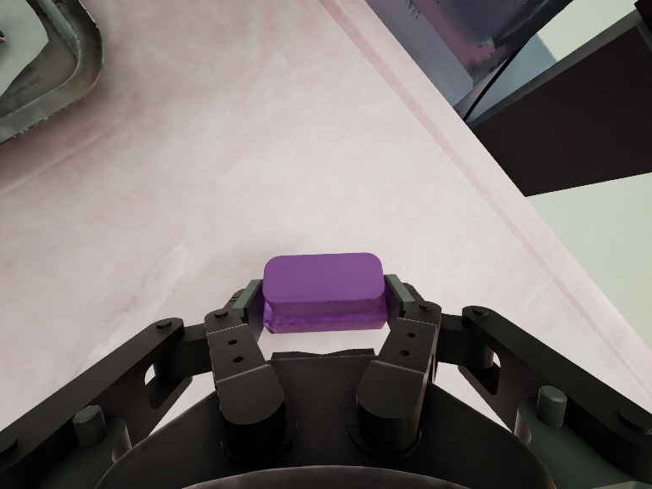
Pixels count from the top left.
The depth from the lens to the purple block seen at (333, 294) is 12.4 cm.
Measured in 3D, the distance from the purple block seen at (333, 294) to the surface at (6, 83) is 21.3 cm.
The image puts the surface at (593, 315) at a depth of 23.4 cm.
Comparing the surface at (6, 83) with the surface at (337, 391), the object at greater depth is the surface at (6, 83).
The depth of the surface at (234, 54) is 18.8 cm.
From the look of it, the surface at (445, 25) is 36.2 cm from the camera.
